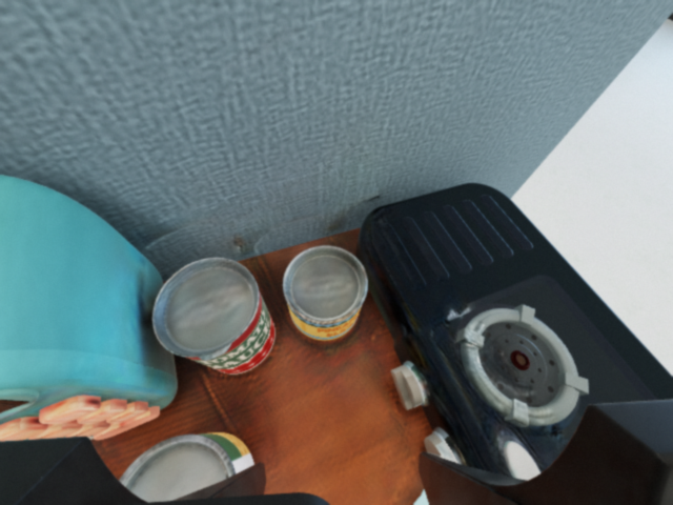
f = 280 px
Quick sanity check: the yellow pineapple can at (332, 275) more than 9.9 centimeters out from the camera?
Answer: yep
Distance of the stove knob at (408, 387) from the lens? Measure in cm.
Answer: 20.3
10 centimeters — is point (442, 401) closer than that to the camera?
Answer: nope
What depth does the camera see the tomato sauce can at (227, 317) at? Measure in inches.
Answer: 7.0
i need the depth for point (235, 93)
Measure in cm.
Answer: 15.9
